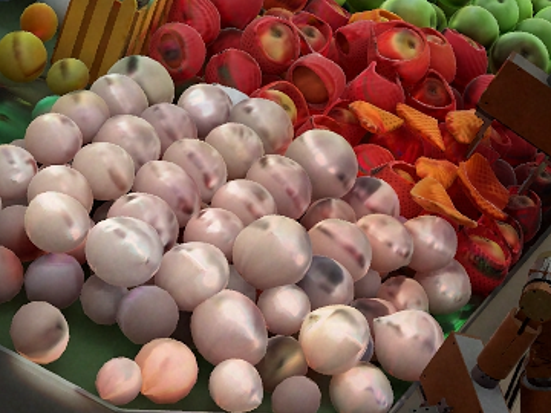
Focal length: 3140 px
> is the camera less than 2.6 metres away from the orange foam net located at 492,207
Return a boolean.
false
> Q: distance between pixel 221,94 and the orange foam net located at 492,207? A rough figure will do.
0.4 metres
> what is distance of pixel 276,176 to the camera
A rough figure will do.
4.2 metres
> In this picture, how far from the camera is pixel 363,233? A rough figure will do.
4.2 metres
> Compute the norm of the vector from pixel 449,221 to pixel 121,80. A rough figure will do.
0.5 metres
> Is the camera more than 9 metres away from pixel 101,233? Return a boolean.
false
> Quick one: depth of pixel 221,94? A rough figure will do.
4.3 metres
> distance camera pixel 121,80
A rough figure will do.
4.2 metres
